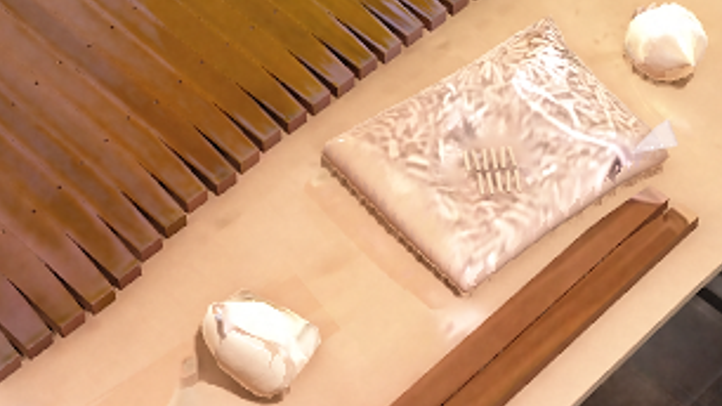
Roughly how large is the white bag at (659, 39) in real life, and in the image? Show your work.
Physical size ≈ 10.3 cm
Edge pixels: (627, 29), (702, 54)
Size in pixels = sqrt((702 - 627)^2 + (54 - 29)^2) = 79 px
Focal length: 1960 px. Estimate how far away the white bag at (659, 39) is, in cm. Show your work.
Distance from the camera = focal length * physical size / size in pixels = 1960 * 10.3 / 79 = 255.5 cm
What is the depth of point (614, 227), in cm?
226.4
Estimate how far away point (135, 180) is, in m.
2.300
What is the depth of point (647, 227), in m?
2.265
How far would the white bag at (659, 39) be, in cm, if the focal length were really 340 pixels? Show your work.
Distance from the camera = focal length * physical size / size in pixels = 340 * 10.3 / 79 = 44.3 cm
